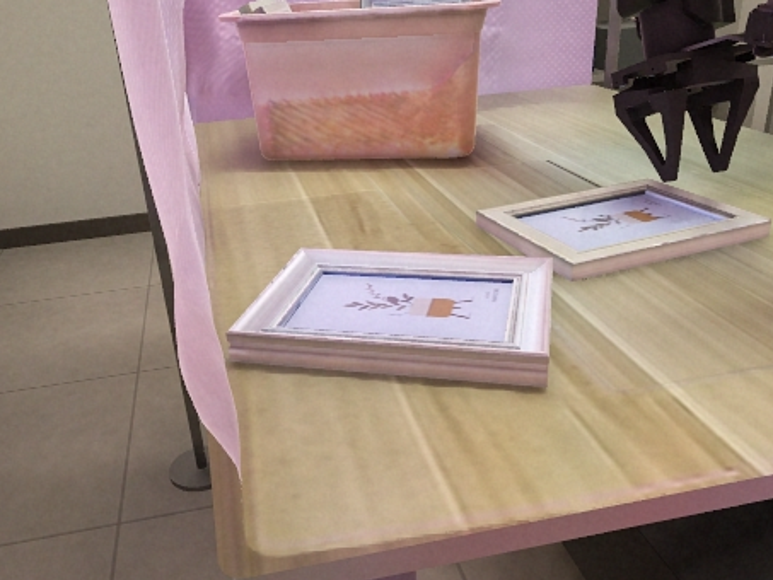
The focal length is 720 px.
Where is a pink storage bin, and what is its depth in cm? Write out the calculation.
Position in the image: (406, 98)
Opposite edges: (249, 81), (477, 77)
Size in the image = √((477 - 249)² + (81 - 77)²) = 228 px
Physical size ≈ 27.1 cm
Depth = focal length × physical size / size in the image = 720 × 27.1 / 228 = 85.6 cm
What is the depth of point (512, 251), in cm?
59.3
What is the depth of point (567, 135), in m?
0.948
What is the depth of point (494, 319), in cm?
46.2
